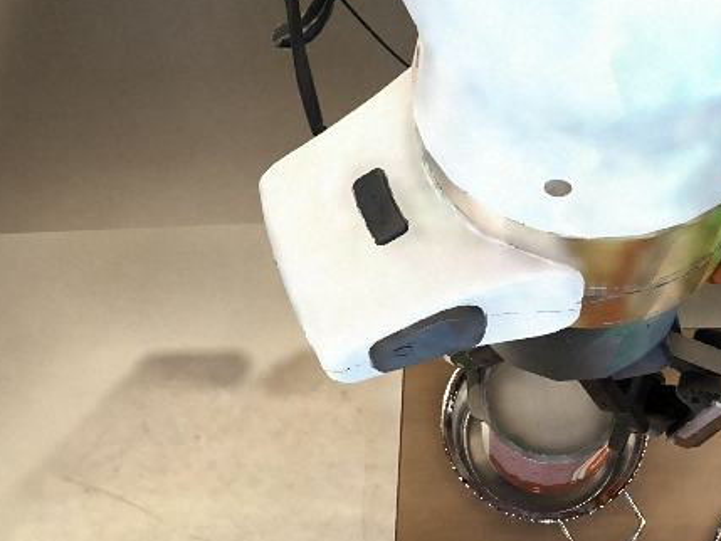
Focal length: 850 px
Operator: Which is nearer in depth, the spot at [515, 387] or the spot at [599, 108]?
A) the spot at [599, 108] B) the spot at [515, 387]
Robot: A
Operator: Quick check: how far is the spot at [54, 168] from the spot at [432, 325]?
A) 57.4 in B) 212.1 in C) 110.3 in
Robot: A
Operator: Say the depth of the spot at [54, 168].
A) 90.4 in B) 60.6 in C) 27.3 in D) 40.7 in
Robot: B
Operator: Which is further into the scene, the spot at [378, 491] or the spot at [432, 325]?
A) the spot at [378, 491] B) the spot at [432, 325]
Robot: A
Operator: what depth is the spot at [142, 459] at
A) 103.6 in B) 473.5 in C) 48.4 in D) 221.5 in
Robot: C
Operator: How far off is the spot at [68, 476] from whoever took this picture?
A) 81.3 in B) 48.7 in
Robot: B
